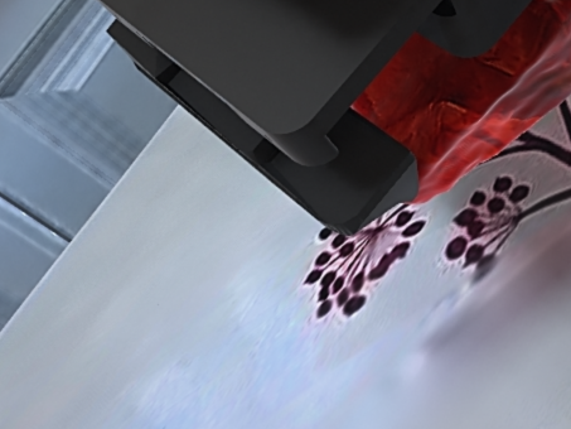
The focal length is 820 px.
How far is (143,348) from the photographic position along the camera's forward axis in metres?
0.399

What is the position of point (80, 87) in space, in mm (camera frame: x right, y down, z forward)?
(-167, -106, 697)

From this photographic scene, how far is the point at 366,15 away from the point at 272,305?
230 mm

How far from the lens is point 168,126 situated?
1.812 ft

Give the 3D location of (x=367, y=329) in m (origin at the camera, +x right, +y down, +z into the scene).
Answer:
(0.029, 0.040, 0.293)

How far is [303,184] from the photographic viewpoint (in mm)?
153

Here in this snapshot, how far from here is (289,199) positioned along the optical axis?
38.6 cm

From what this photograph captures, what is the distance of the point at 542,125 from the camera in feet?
0.948

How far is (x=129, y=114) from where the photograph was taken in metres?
0.724

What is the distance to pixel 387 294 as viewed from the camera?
11.66 inches

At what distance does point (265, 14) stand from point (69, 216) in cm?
57.8

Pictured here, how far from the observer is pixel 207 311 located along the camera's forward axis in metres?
0.379

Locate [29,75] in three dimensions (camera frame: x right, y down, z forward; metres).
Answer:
(-0.201, -0.113, 0.678)

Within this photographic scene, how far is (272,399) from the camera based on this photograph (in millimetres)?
309

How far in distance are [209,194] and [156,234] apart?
3.9 centimetres
